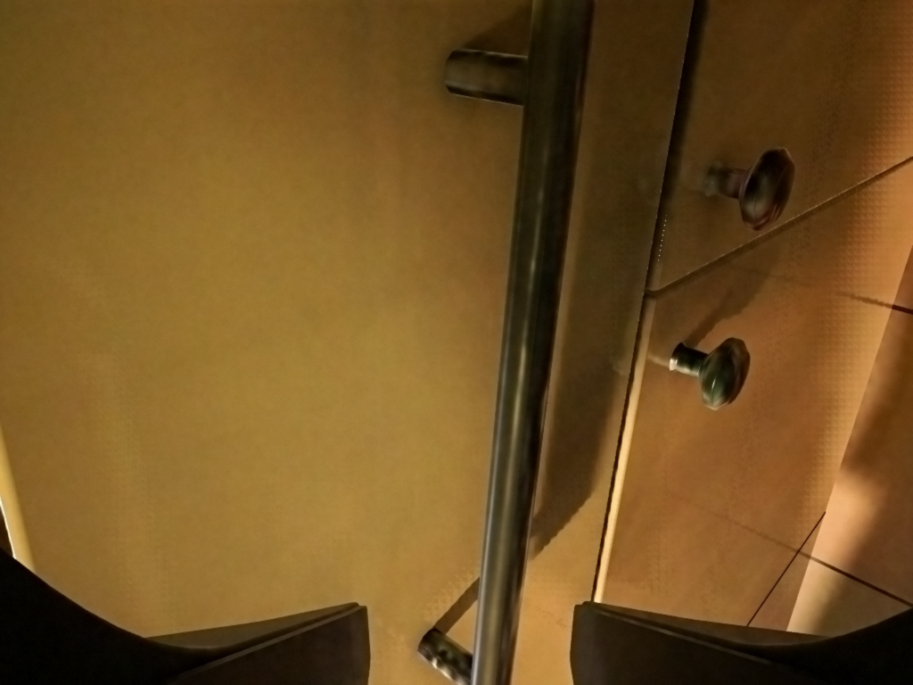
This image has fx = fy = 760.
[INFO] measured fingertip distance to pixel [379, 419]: 7 centimetres.
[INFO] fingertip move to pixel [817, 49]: 16 centimetres right, then 6 centimetres up, then 27 centimetres forward.
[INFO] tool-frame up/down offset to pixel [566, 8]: 8 centimetres up.
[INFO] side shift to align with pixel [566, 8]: 2 centimetres right.
